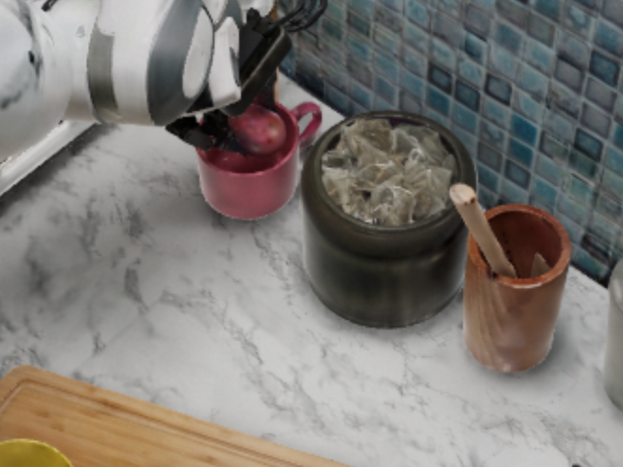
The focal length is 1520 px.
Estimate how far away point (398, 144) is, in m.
1.40
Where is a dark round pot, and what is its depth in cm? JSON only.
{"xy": [409, 257], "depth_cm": 135.6}
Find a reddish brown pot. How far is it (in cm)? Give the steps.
Location: (516, 319)
Edge pixels: (465, 279), (562, 297)
Size in pixels = √((562 - 465)² + (297 - 279)²) = 99 px
Physical size ≈ 8.8 cm
Distance from the camera = focal length · physical size / size in pixels = 1520 · 8.8 / 99 = 135.1 cm
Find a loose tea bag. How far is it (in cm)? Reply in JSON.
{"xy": [431, 149], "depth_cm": 139.4}
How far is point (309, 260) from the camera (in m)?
1.44
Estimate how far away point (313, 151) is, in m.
1.40
